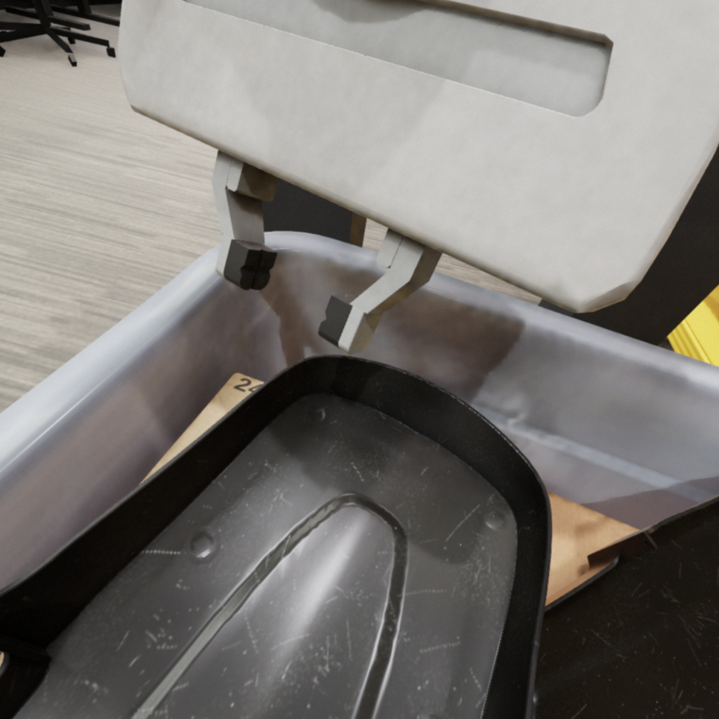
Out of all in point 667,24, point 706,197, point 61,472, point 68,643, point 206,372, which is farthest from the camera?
point 706,197

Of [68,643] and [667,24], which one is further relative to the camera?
[68,643]

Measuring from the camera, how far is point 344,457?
0.199 metres

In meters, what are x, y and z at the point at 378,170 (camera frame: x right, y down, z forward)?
(0.006, -0.055, 0.110)

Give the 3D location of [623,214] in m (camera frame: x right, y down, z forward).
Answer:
(0.061, -0.033, 0.086)

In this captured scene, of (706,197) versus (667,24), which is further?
(706,197)

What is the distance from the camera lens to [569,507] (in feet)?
0.777

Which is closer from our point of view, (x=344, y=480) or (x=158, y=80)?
(x=158, y=80)

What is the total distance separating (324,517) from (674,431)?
236mm

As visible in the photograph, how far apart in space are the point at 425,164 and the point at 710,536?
11.02 inches

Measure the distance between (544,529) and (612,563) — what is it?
0.235ft

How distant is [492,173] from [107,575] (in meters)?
0.185

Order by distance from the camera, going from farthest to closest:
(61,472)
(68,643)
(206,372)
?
(206,372)
(61,472)
(68,643)

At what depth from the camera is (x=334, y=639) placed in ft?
0.476

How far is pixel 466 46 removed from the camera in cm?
9.7

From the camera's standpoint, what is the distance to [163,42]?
139mm

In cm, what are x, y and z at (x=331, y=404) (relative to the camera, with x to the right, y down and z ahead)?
(-1.6, 2.6, 21.5)

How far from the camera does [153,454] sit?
0.209 metres

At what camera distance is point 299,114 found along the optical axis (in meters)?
0.119

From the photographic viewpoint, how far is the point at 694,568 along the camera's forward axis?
0.701 ft

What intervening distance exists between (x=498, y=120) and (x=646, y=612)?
0.823 ft

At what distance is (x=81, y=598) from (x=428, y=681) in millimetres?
127

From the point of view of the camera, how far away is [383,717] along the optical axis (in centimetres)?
12.9
